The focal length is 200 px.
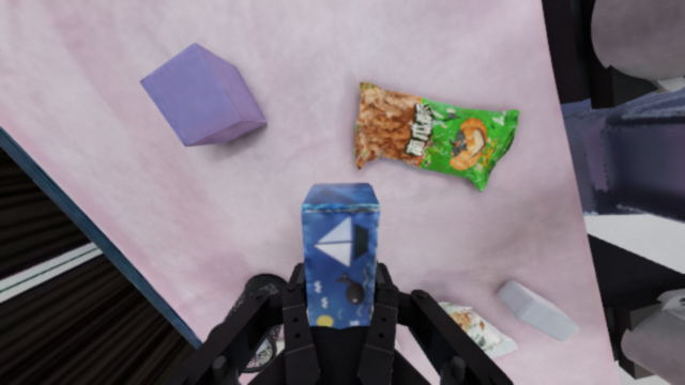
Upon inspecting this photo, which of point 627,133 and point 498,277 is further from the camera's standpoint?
point 627,133

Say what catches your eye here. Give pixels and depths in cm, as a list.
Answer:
- blue box [352, 209]: 12.1 cm
- purple cube [208, 92]: 19.3 cm

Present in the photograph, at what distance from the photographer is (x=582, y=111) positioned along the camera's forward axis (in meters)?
0.401

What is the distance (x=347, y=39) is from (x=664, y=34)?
29.6 centimetres

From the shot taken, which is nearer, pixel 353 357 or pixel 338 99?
pixel 353 357

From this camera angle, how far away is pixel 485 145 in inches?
9.70

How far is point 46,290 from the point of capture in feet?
1.505

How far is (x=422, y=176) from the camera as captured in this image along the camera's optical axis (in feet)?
0.932

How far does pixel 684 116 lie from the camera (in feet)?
0.967

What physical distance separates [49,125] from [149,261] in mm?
231

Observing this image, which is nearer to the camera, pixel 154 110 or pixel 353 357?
pixel 353 357

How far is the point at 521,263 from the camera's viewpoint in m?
0.320

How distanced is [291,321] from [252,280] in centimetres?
27.8

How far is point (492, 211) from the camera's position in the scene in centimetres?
29.6

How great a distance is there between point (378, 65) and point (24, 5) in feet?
1.399

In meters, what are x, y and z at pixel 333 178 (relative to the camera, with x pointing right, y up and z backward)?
(-0.013, 0.021, -0.288)

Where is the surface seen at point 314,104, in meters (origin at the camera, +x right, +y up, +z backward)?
(-0.037, 0.115, -0.260)

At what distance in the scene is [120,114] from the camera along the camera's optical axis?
270mm
